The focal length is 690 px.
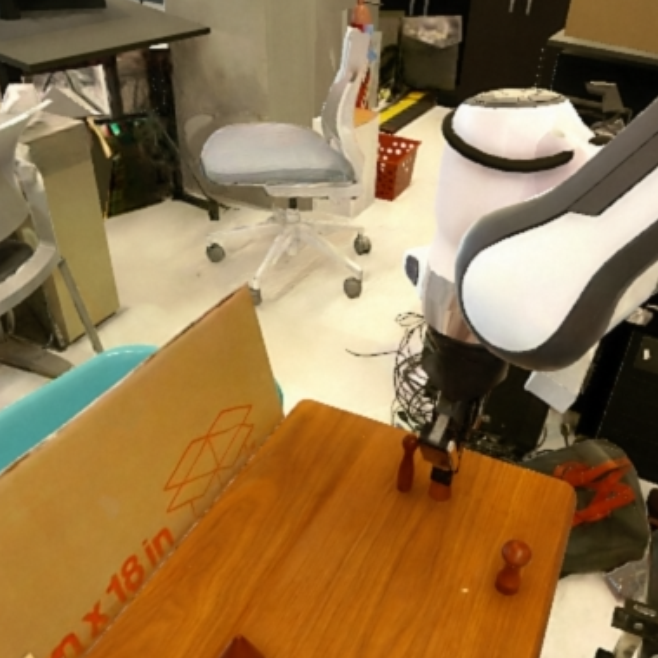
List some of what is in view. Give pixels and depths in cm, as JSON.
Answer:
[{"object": "white chair", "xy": [273, 146], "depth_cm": 244.3}]

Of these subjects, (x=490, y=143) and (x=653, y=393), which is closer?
(x=490, y=143)

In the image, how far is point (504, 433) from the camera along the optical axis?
1835 mm

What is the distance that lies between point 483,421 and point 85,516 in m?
1.409

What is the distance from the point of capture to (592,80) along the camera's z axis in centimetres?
198.3

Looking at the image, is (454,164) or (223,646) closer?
(454,164)

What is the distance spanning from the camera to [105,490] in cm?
60.4

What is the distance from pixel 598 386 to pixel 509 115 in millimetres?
1523

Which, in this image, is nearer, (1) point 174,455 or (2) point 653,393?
(1) point 174,455

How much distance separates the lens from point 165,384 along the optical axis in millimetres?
663

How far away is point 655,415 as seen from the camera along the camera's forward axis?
166.7 centimetres

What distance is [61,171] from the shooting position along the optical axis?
2.004 m

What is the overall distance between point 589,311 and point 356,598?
14.88 inches

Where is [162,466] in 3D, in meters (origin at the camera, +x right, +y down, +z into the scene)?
(-0.155, 0.130, 0.664)

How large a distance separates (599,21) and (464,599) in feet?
5.835

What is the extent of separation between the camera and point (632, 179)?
1.051ft

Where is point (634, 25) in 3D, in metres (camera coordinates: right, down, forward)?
(0.822, -0.814, 1.833)

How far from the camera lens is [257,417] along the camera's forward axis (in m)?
0.798
